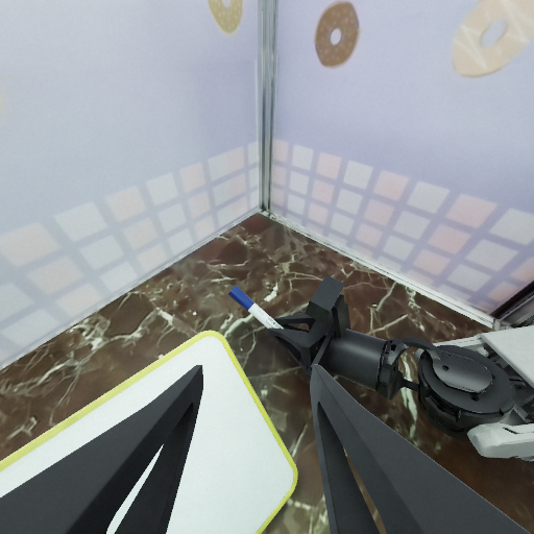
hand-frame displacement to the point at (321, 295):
right by 6 cm, down by 2 cm, forward by 13 cm
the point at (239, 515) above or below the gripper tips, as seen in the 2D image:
below
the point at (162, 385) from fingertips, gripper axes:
left by 10 cm, down by 9 cm, forward by 8 cm
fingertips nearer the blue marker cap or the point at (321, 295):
the point at (321, 295)
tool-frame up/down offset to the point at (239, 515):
down by 23 cm
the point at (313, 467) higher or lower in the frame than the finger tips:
lower
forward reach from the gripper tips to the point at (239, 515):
5 cm
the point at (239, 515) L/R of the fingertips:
left
